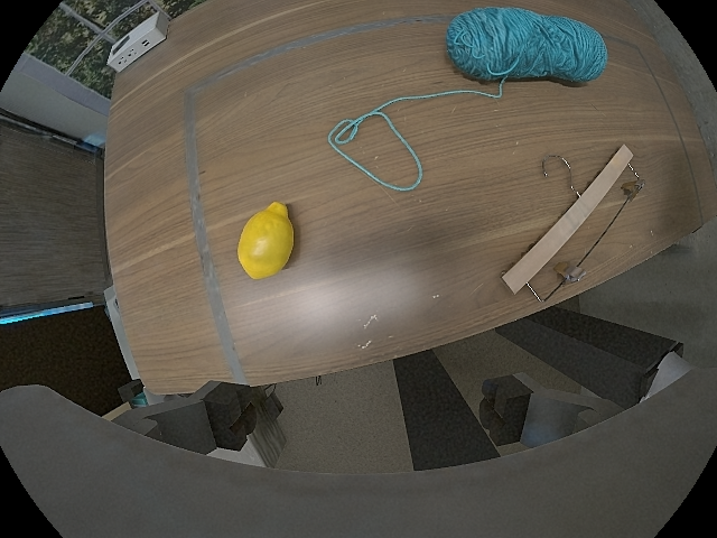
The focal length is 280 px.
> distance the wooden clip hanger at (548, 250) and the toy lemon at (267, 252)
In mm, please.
332
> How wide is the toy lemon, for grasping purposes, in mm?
68
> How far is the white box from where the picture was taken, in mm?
290
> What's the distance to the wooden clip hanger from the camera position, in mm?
289
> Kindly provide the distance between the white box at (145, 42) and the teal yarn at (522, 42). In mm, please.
649
